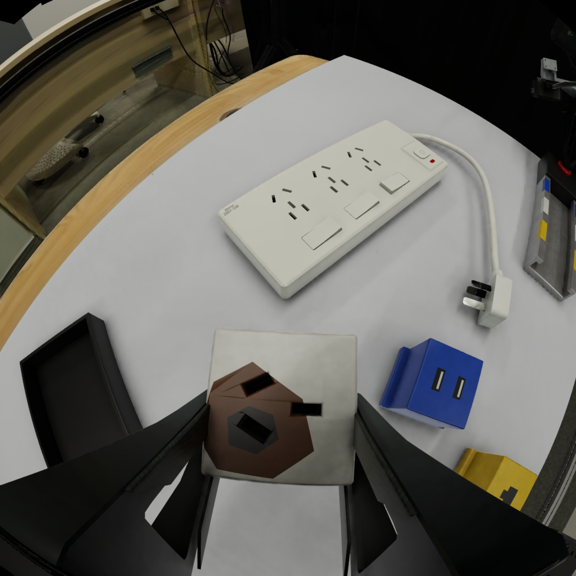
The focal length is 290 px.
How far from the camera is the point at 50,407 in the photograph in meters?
0.178

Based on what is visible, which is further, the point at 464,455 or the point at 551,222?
the point at 551,222

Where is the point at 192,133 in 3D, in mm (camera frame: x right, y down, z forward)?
(-129, -210, 336)

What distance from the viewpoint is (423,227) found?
0.243 meters

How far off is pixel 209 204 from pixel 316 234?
0.377ft

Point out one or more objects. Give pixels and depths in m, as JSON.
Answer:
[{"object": "white plug", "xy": [490, 317], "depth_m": 0.181}, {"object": "white block", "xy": [258, 375], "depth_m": 0.080}, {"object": "blue block", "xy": [429, 370], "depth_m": 0.150}, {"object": "white power cord", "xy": [492, 232], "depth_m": 0.212}, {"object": "white power strip", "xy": [303, 200], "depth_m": 0.222}]

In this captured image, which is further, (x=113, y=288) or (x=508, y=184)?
(x=508, y=184)

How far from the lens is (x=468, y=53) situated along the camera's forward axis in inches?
28.42

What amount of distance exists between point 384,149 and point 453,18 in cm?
109.8

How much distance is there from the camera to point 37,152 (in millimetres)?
771

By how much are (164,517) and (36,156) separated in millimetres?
1388

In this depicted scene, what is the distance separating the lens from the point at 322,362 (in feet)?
0.265

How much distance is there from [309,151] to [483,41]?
1120 mm

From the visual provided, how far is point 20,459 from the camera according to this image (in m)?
0.158

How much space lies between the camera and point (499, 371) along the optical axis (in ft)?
0.618

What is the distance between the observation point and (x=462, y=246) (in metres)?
0.234

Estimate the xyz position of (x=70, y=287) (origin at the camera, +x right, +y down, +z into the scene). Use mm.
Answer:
(-217, 0, 229)

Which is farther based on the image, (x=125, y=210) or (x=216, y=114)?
(x=216, y=114)
